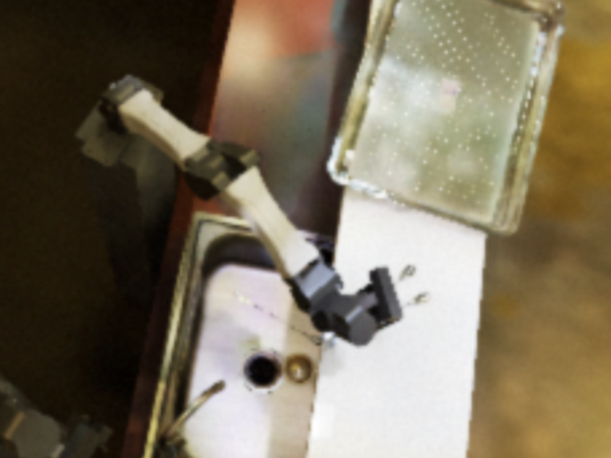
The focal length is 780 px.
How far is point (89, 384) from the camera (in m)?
2.41
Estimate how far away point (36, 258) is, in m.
2.50
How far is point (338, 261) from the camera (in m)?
1.53
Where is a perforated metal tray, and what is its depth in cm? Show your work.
Pixel: (491, 148)
Endpoints: (362, 62), (541, 120)
Size in pixels = sqrt((541 - 362)^2 + (120 - 62)^2) = 188 px
Actual size ≈ 39.2 cm
Distance from the camera = focal length * actual size / size in pixels = 780 * 39.2 / 188 = 162.6 cm
